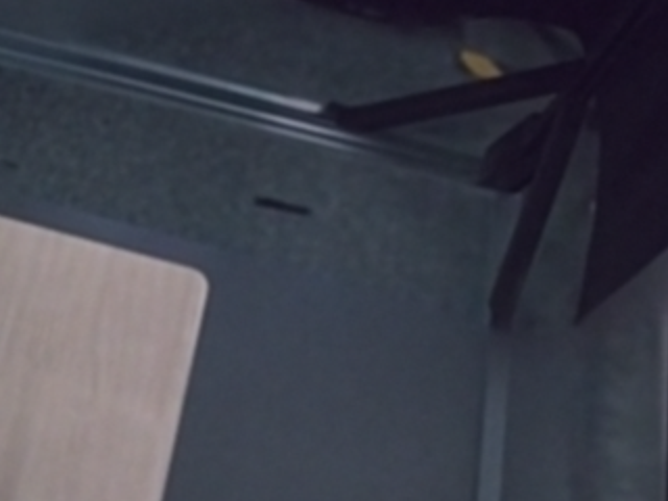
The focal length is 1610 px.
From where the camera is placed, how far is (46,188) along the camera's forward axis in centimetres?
275.5

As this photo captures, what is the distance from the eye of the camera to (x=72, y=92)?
285.2 cm

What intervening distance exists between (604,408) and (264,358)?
630mm

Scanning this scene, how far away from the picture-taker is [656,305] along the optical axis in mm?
3010

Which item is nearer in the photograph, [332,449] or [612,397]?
[332,449]

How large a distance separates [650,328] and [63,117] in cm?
114.0

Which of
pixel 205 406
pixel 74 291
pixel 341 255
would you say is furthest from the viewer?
pixel 341 255

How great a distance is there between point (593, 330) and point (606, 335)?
2.5 cm

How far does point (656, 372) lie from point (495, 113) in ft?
1.916

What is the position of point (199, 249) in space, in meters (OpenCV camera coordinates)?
(-0.233, -0.002, 2.787)

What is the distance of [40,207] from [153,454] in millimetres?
927

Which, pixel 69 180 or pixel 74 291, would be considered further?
pixel 69 180

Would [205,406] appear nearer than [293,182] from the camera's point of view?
Yes

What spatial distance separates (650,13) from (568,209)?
615 millimetres

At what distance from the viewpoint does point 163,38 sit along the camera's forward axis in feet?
9.703

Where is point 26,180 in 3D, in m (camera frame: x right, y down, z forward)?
(-0.526, -0.120, 2.750)

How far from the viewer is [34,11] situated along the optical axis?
9.526 ft

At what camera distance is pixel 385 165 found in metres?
2.973

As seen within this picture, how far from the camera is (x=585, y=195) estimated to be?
10.091 feet

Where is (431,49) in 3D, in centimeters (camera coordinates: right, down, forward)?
(18.9, -39.3, 312.4)

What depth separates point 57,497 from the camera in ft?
6.087

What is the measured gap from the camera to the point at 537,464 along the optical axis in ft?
9.158

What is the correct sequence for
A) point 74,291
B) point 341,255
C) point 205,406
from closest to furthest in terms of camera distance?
point 74,291, point 205,406, point 341,255
